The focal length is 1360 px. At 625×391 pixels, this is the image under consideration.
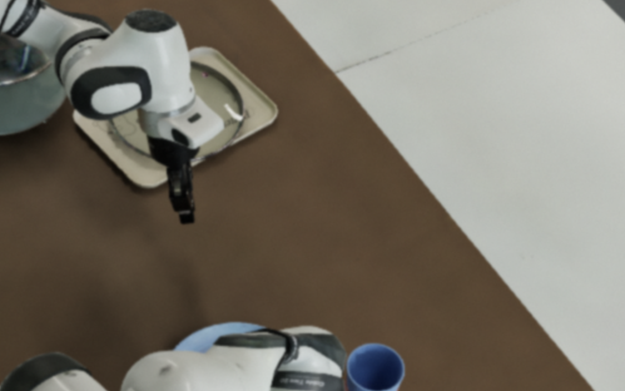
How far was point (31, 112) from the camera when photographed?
2.295 metres

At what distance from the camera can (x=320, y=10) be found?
8.639 feet

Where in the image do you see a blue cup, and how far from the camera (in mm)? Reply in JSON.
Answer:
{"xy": [370, 360], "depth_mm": 1981}

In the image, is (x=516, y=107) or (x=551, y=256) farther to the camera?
(x=516, y=107)

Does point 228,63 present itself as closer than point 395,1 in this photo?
Yes

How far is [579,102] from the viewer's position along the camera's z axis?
253.1cm

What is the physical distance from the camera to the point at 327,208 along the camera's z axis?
2305 mm

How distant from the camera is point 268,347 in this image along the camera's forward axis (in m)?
1.550

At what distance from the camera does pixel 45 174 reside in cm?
229.9

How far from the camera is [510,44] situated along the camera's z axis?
2615 mm

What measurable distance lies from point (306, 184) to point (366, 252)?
0.564 ft

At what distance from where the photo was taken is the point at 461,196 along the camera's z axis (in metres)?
2.353

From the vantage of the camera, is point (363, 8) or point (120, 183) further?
point (363, 8)

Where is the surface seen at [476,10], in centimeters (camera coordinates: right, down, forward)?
(32.2, -36.2, 267.5)

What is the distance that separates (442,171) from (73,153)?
0.633m

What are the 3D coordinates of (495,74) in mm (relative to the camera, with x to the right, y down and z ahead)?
(344, -227, 2558)

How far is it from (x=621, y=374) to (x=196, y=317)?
0.681 m
